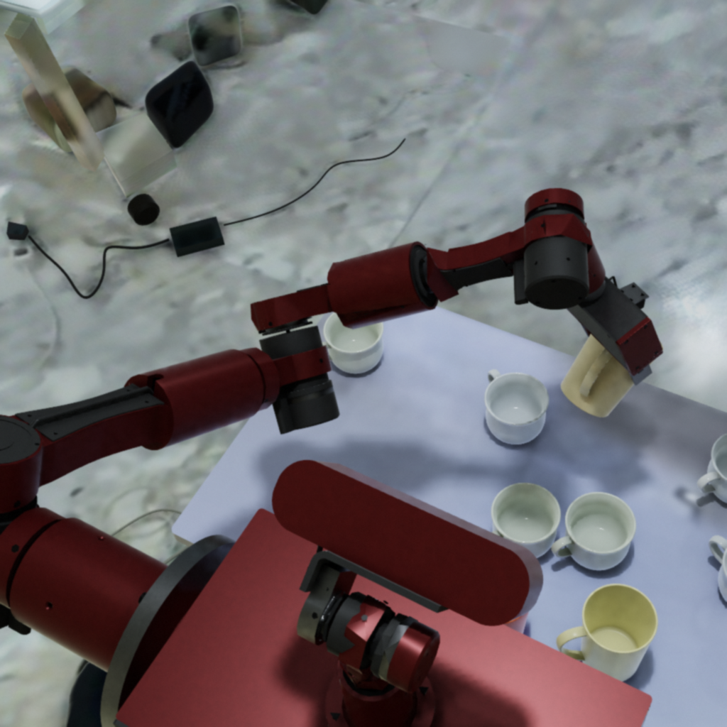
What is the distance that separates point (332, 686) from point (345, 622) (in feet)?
0.43

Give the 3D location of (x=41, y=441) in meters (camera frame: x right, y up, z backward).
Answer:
(-0.265, -0.064, -0.913)

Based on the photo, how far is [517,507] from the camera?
1415 mm

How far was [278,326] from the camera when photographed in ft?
3.87

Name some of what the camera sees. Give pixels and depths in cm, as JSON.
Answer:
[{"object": "small black charger", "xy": [192, 237], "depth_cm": 276.3}, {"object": "black rounded block", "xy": [186, 86], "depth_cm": 299.2}, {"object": "pale yellow mug", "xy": [626, 635], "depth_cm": 131.4}, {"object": "white cup", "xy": [520, 410], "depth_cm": 151.8}]

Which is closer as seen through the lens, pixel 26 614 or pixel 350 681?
pixel 350 681

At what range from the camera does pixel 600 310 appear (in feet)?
3.85

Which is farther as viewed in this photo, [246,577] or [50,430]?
[50,430]

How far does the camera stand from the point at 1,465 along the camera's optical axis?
0.87 metres

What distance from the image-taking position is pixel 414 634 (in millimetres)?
606

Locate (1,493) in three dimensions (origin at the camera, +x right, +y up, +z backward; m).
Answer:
(-0.288, -0.103, -0.880)

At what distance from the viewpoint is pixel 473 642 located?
2.435ft

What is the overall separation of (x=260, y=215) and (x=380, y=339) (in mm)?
1349

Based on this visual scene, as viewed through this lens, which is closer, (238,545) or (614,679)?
(614,679)

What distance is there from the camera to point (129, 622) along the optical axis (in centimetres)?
78.6

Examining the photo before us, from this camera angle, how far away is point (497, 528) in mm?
1344

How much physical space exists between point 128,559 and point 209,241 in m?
1.95

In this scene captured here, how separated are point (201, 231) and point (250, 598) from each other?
2.09 metres
